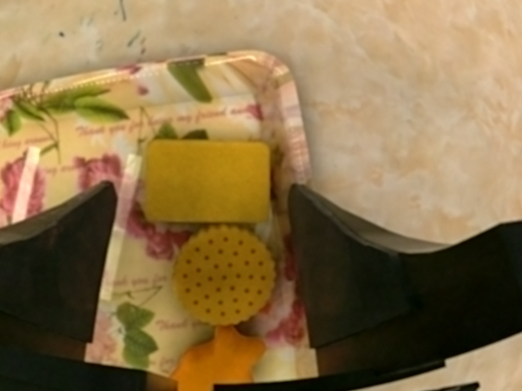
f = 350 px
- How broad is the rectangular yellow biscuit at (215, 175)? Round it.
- Probably around 0.04 meters.
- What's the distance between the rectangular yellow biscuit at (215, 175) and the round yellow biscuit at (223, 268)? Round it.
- Estimated: 0.04 meters.
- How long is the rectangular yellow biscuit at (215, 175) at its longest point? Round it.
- It measures roughly 0.06 meters.
